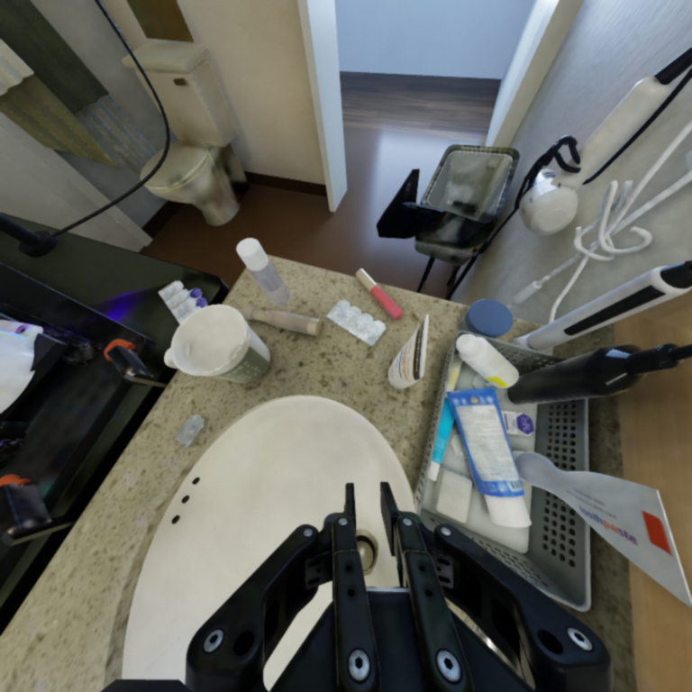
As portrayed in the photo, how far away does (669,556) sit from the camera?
0.12 meters

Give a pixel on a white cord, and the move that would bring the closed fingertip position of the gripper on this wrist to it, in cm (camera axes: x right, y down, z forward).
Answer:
(605, 235), offset (31.7, -25.6, 10.9)

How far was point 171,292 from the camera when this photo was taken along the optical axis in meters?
0.39

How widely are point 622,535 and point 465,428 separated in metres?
0.13

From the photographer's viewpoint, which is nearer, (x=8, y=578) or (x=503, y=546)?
(x=503, y=546)

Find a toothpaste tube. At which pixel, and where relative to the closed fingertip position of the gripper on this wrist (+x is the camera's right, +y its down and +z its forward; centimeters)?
(637, 507), offset (17.1, -1.0, -2.4)

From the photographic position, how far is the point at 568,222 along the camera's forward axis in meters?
0.37

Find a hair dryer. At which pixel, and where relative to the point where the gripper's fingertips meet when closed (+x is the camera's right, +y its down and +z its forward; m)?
(545,193), offset (0.346, -0.391, 0.219)

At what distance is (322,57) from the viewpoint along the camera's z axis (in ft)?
3.38

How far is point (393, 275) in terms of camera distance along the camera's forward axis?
4.661 ft

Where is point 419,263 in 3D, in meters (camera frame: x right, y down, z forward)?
(0.510, -0.572, 1.440)

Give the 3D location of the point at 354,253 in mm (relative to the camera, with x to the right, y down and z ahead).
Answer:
(63, -675, 1517)

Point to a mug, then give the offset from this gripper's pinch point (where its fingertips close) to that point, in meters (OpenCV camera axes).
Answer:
[214,327], offset (-0.202, -0.140, 0.137)

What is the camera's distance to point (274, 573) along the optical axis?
0.09 metres

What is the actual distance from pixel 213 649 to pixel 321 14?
182.7cm

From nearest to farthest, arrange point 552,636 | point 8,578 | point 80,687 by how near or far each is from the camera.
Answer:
point 552,636 < point 80,687 < point 8,578

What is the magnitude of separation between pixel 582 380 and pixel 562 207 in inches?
13.91

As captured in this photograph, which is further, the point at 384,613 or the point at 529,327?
the point at 529,327

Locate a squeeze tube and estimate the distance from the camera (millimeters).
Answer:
[485,423], 258 millimeters

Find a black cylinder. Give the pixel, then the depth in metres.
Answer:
[610,366], 0.175 metres

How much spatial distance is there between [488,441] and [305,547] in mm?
240

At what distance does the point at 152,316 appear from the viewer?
1.297 feet

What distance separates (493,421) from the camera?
0.847 feet
